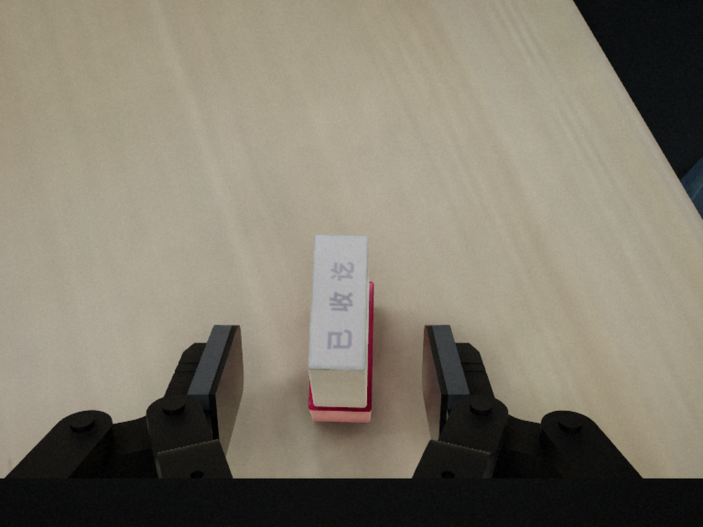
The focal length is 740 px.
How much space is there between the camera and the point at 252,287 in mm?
243

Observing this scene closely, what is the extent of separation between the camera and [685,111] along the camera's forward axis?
43.1 cm

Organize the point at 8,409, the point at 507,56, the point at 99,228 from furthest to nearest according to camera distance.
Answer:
the point at 507,56 > the point at 99,228 > the point at 8,409

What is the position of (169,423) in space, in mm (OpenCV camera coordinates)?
(-39, 34, 159)

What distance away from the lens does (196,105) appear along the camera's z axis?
26.7 centimetres

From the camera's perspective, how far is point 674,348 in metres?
0.235

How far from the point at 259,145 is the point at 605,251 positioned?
4.87 inches

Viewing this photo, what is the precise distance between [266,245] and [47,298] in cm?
7.3

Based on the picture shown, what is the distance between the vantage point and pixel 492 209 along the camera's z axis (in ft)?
0.827

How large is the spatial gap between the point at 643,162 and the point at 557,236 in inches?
1.67

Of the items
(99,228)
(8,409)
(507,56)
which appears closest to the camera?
(8,409)

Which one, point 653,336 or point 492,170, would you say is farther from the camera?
point 492,170

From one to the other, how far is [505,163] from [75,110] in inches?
6.07

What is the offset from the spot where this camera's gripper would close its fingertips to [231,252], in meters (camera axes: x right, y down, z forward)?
(-0.035, -0.031, 0.041)

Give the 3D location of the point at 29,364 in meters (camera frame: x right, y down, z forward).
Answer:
(-0.102, 0.032, 0.234)

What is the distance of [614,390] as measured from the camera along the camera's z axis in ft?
0.757

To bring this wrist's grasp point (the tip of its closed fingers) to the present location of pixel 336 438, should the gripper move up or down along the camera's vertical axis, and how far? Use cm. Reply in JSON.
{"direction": "down", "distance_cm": 2.7}

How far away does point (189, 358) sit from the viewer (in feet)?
0.634

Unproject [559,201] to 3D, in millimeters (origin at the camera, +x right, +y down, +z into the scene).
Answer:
(71, -21, 253)

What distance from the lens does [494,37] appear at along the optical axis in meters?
0.276

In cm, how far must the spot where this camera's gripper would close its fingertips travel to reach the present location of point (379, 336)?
3.5

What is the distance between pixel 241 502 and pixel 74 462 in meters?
0.118

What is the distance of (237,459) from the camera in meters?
0.224

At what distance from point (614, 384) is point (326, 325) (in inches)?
4.30

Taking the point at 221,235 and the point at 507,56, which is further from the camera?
the point at 507,56

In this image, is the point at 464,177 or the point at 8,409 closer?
the point at 8,409

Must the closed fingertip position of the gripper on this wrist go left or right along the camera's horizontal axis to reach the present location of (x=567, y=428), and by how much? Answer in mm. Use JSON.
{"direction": "right", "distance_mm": 51}
